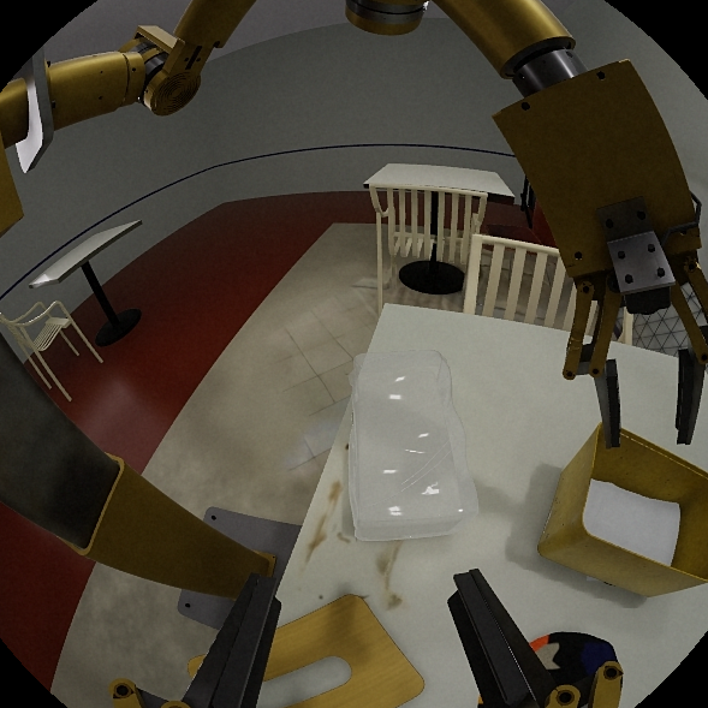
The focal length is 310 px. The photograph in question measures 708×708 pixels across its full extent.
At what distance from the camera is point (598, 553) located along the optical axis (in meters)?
0.16

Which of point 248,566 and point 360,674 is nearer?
point 360,674

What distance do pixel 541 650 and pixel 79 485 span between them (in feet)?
1.79

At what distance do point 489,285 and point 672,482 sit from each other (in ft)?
2.09

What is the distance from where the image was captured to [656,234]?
0.09 m

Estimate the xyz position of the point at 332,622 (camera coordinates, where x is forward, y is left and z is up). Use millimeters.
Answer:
(207, 20, -248)

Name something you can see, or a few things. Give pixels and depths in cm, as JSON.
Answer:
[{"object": "yellow box", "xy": [560, 539], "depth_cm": 19.5}, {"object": "slatted chair", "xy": [402, 238], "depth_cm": 139.0}, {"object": "tissue box lid", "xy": [386, 665], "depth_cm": 17.0}, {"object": "plastic wrapper", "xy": [391, 396], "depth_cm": 29.8}]

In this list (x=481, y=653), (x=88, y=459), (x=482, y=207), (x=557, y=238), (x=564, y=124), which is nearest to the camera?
(x=481, y=653)

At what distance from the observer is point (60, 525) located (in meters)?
0.20

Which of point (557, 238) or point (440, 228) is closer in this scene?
point (557, 238)

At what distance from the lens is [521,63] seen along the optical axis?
0.08 meters

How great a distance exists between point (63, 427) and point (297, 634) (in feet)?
1.12

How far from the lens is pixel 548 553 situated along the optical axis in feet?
0.70

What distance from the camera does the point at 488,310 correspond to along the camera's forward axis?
0.78m

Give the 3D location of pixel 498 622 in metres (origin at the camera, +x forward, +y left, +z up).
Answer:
(0.071, -0.053, -0.096)

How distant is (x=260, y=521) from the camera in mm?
926

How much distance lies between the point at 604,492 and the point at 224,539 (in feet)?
2.36

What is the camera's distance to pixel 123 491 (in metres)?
0.31
